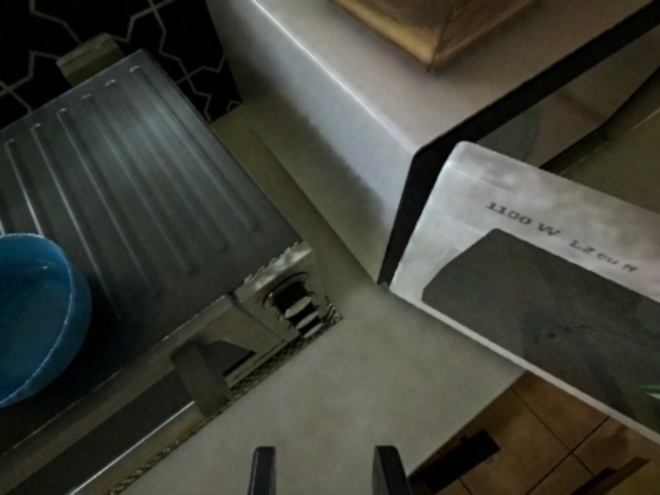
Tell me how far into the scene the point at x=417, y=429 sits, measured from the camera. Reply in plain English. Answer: Roughly 0.416 metres from the viewpoint.
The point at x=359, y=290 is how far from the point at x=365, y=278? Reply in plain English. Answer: It's about 0.021 metres.
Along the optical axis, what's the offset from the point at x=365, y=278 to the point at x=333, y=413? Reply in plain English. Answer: Close to -0.068 metres.
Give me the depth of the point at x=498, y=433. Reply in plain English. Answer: Maybe 1.219 metres.
